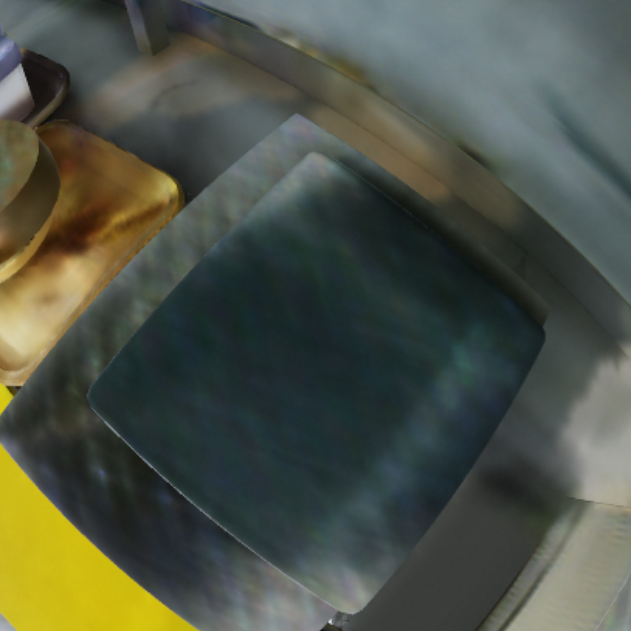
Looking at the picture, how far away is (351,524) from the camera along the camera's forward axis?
129 millimetres

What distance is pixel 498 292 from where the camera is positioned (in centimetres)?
15.8

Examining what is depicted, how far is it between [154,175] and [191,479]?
0.715 feet

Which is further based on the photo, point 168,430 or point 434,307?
point 434,307

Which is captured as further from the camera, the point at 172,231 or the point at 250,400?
the point at 172,231

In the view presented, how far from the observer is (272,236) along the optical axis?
15.3 cm

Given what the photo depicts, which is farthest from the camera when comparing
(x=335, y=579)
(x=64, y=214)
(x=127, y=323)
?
(x=64, y=214)

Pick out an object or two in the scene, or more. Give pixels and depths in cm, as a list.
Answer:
- dark rounded square slab [368, 402]: 14.1 cm

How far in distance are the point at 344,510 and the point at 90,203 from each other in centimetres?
27.3

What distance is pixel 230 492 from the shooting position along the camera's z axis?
0.128m

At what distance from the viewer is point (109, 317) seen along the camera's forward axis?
0.493 ft

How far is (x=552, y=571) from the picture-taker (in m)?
0.152

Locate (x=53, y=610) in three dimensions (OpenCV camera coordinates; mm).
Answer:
(-342, 383, 361)

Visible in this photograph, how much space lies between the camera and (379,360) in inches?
5.71

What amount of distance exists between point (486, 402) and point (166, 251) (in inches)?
5.51

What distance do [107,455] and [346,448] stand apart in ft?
0.295

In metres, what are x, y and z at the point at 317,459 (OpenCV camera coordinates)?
(0.001, 0.049, 0.134)

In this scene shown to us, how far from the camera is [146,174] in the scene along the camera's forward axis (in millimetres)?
264
